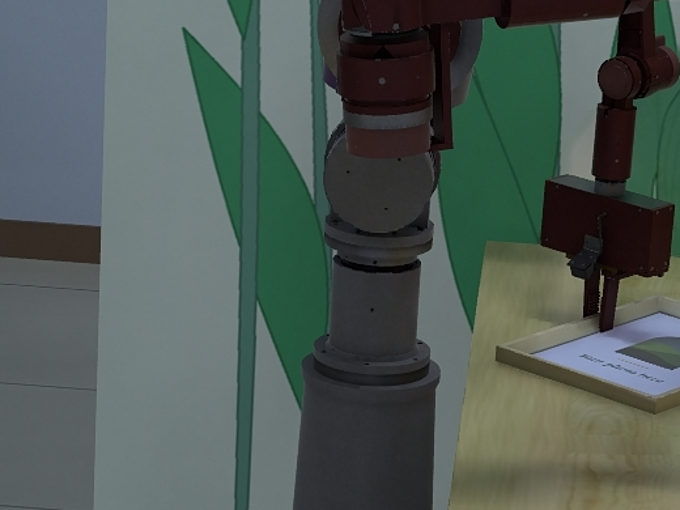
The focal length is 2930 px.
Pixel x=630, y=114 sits three hundred forty-two centimetres from the camera.
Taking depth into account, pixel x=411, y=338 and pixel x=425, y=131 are fifty centimetres apart.
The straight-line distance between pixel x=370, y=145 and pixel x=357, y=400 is fifty-one centimetres.
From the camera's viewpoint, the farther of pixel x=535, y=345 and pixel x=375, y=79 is pixel x=535, y=345.
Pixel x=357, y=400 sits three hundred thirty-two centimetres from the camera.
